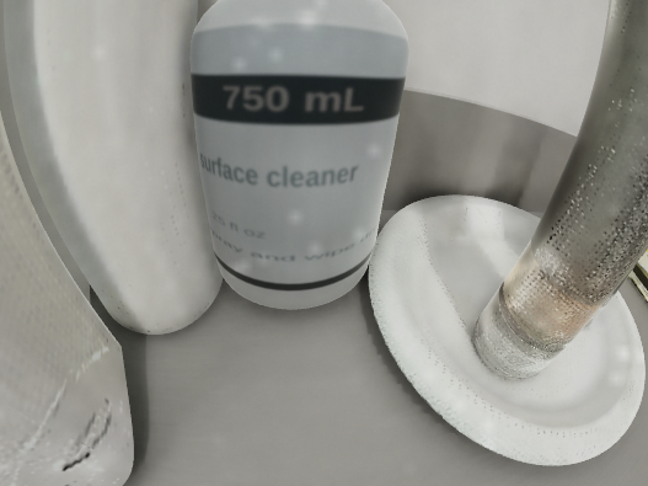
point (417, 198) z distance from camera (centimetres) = 23
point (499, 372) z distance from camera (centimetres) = 12
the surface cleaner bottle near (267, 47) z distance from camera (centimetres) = 7
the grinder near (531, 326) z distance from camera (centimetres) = 10
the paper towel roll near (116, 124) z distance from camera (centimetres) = 7
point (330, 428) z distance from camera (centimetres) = 10
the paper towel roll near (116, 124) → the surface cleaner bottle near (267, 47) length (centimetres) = 5
